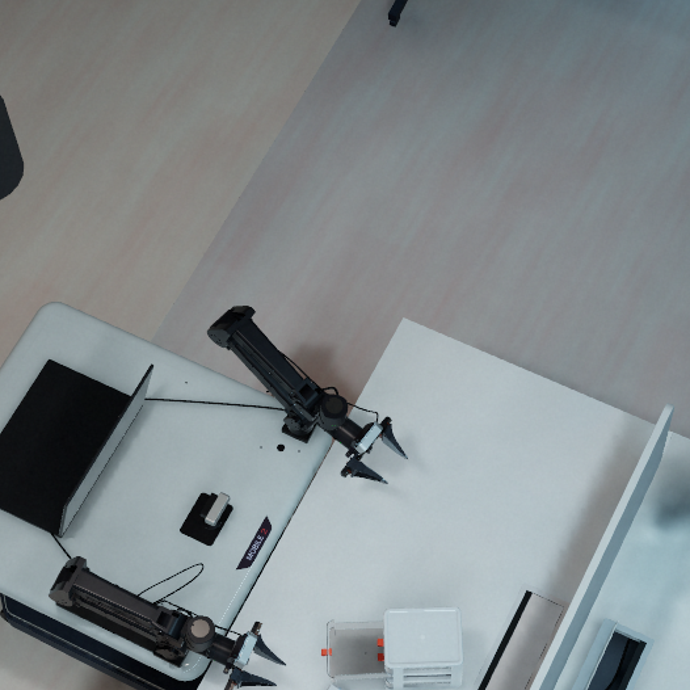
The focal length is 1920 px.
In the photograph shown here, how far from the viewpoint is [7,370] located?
14.990ft

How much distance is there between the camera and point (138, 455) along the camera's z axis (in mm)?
4453

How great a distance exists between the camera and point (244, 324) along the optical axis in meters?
4.282

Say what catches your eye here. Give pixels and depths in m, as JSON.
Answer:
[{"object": "hatch cover", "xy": [503, 681], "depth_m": 4.176}, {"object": "laptop", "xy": [53, 416], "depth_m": 4.484}, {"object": "small drawer cabinet", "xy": [399, 651], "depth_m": 4.057}]

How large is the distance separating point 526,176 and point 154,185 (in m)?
1.101

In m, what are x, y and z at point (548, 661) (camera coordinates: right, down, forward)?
(0.409, 0.635, 3.843)

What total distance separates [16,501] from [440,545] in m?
0.972

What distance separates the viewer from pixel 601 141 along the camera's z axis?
18.745ft

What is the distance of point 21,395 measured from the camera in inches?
178.56

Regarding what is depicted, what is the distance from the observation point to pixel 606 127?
5735mm

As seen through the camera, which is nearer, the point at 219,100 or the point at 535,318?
the point at 535,318

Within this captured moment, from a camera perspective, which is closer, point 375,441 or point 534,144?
point 375,441

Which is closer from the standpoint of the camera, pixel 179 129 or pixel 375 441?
pixel 375 441

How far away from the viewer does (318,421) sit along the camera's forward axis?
4.269 metres

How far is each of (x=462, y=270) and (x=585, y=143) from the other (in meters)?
0.573

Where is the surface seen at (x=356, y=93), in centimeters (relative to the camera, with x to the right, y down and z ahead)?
(3.4, -76.1, 581.9)

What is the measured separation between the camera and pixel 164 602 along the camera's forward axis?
14.051ft

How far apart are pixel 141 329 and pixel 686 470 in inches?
69.27
